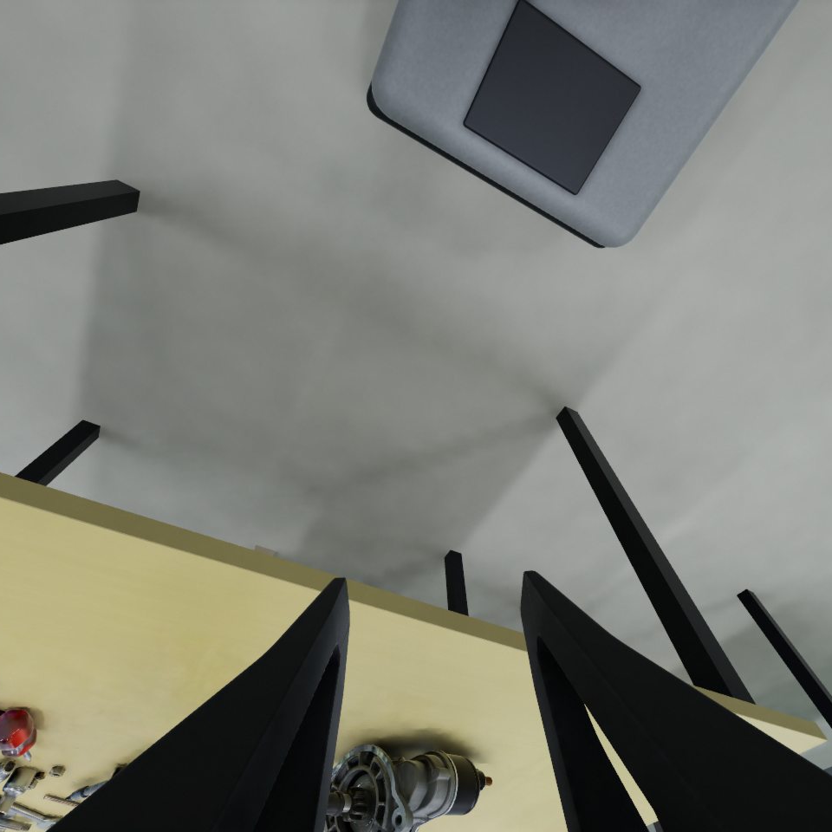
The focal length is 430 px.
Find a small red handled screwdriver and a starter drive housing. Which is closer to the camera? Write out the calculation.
Small red handled screwdriver: pixel (11, 736), depth ≈ 38.5 cm
Starter drive housing: pixel (465, 795), depth ≈ 44.0 cm
Depths: 38.5 < 44.0
Closer to the camera: small red handled screwdriver
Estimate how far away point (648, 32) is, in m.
0.56
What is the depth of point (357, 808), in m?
0.41
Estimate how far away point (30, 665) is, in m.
0.37
